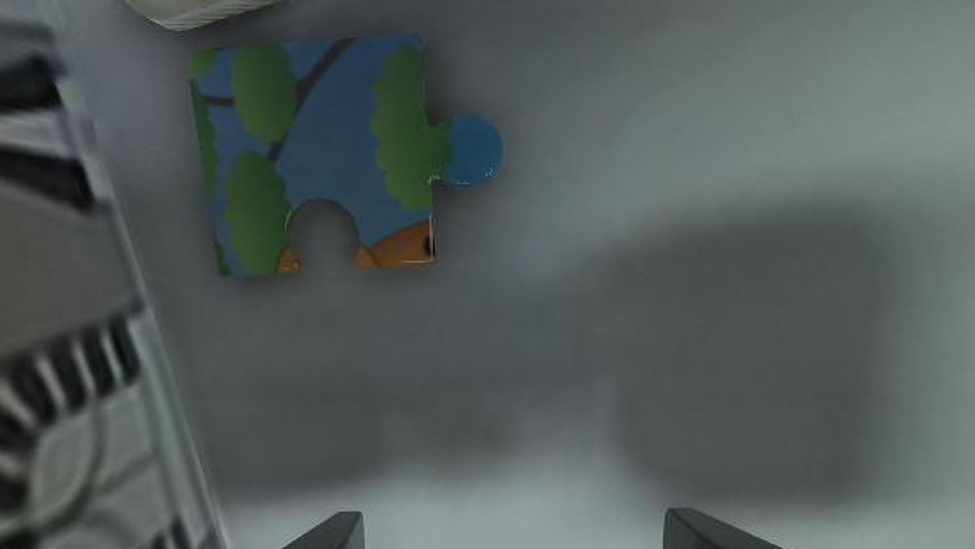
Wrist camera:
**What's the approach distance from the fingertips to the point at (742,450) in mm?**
24 mm.

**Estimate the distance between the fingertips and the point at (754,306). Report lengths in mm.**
65 mm.

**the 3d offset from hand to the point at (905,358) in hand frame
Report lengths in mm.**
79 mm right, 26 mm up, 22 mm forward.

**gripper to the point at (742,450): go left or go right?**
Right.

